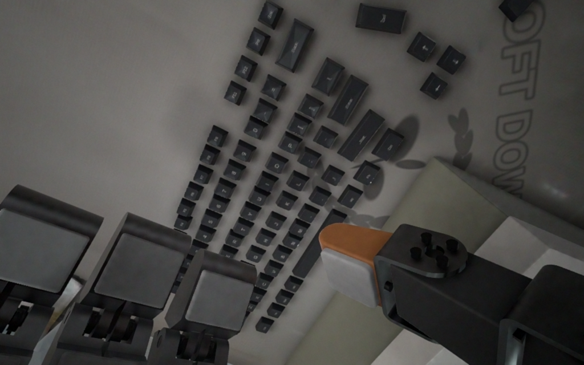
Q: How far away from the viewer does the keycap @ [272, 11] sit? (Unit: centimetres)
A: 22.8 cm
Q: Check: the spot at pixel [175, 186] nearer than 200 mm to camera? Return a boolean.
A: false
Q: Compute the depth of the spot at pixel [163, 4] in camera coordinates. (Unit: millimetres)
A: 232 mm
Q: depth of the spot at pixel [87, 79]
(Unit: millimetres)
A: 256 mm
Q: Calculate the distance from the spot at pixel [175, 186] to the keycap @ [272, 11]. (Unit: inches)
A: 7.1 in
